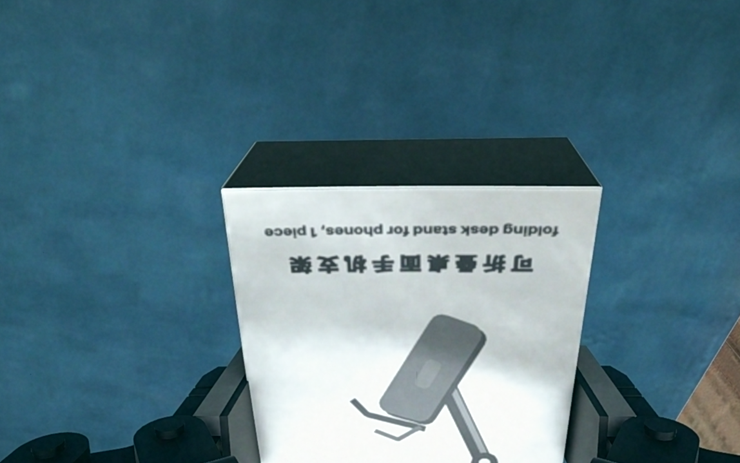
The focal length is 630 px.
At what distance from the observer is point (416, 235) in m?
0.115

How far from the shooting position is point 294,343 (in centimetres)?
12.6

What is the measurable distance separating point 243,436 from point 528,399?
0.059 meters

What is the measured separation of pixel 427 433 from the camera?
0.134 m

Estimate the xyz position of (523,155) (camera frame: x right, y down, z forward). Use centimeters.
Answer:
(3.0, -1.5, 12.3)

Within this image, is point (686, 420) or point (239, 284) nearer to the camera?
point (239, 284)

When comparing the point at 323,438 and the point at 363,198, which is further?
the point at 323,438

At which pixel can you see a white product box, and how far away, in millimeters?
(356, 302), 122 millimeters

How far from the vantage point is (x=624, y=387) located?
13.2cm

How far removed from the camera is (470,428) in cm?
13.3

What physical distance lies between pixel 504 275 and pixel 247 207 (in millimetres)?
49

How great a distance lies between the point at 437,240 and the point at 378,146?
0.027 meters

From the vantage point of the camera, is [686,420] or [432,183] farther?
[686,420]

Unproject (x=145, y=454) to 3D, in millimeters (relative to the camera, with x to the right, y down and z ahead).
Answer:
(-36, 36, 102)

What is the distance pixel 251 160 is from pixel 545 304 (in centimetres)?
6.4

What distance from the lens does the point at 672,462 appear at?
0.314ft

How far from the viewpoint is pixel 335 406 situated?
0.435 feet

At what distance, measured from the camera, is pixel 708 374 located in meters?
0.994
